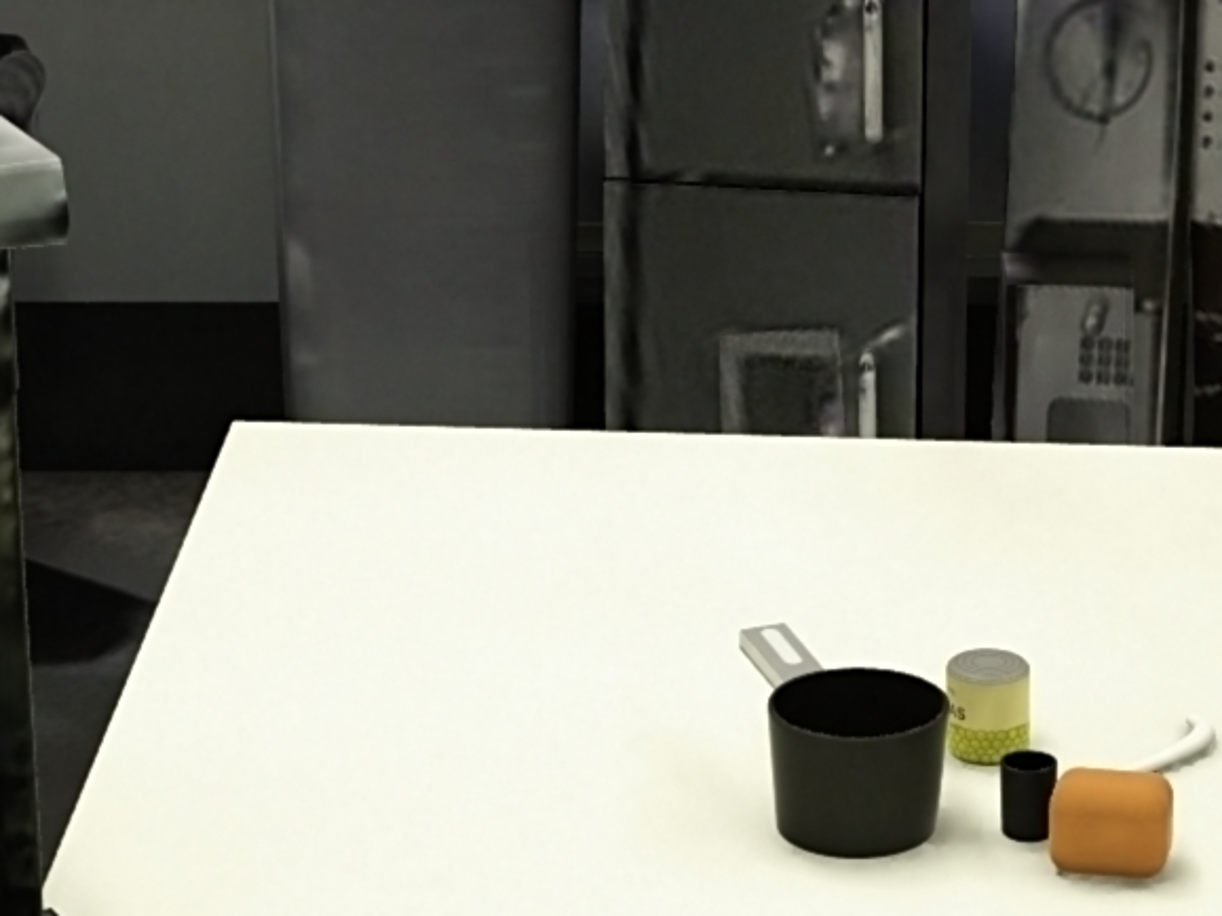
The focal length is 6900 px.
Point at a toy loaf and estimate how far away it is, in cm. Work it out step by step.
Pixel: (1134, 815)
Opposite edges: (1049, 818), (1173, 827)
Size in the image = √((1173 − 1049)² + (827 − 818)²) = 124 px
Actual size ≈ 6.2 cm
Distance from the camera = focal length × actual size / size in the image = 6900 × 6.2 / 124 = 345.0 cm
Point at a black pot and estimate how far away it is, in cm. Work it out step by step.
Pixel: (889, 724)
Opposite edges: (770, 752), (949, 714)
Size in the image = √((949 − 770)² + (752 − 714)²) = 183 px
Actual size ≈ 9.2 cm
Distance from the camera = focal length × actual size / size in the image = 6900 × 9.2 / 183 = 346.9 cm
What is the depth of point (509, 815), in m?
3.534
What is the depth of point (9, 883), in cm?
334.8
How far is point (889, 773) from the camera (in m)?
3.464
